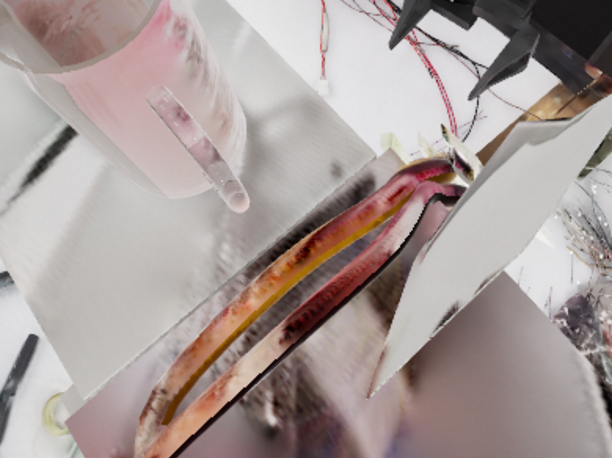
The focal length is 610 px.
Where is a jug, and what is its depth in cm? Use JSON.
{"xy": [101, 69], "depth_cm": 25.8}
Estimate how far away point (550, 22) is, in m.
1.40
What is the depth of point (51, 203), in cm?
41.7
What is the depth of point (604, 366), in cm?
62.8
